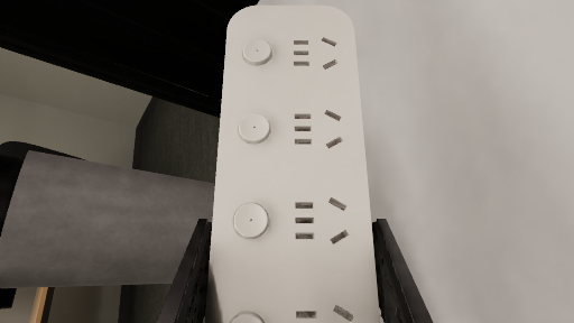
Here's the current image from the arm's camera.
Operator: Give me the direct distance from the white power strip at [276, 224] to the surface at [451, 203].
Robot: 13.9 cm
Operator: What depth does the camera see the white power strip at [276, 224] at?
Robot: 12.8 cm
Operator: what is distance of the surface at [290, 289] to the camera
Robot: 12.0 cm
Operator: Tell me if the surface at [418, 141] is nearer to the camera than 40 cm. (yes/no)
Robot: yes
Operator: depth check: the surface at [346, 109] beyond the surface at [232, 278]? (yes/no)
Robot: yes
